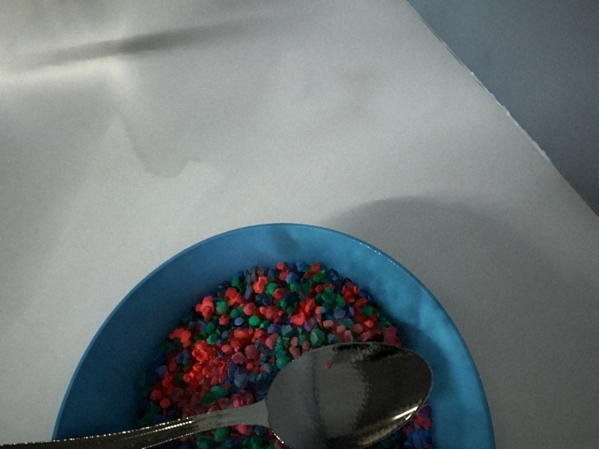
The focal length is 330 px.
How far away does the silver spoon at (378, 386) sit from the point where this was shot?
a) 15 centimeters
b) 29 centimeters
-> a)
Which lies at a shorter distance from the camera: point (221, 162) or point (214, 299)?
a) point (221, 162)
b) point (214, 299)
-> b)
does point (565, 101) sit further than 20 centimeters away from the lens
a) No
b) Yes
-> b)
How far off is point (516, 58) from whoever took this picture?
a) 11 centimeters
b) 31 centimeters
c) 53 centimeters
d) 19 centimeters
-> b)
